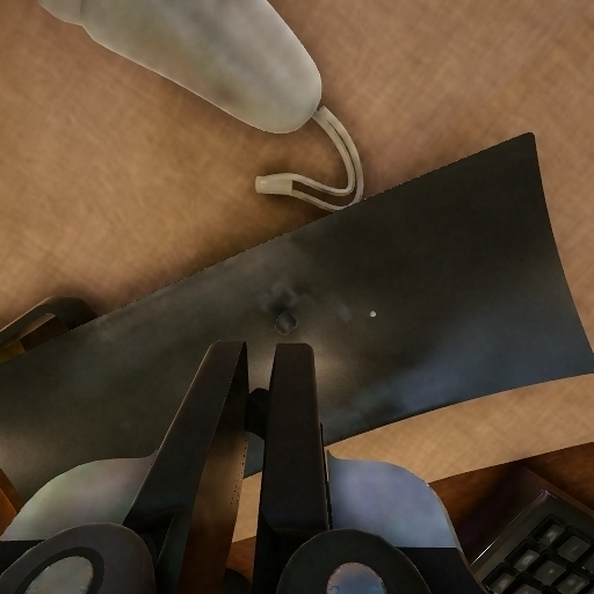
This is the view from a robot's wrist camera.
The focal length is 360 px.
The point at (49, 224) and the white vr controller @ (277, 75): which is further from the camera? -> The point at (49, 224)
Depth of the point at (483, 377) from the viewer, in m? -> Around 0.162m
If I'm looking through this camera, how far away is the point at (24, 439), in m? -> Around 0.167m
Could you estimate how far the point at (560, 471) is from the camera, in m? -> Around 0.211m
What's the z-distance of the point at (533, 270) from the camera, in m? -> Around 0.147m
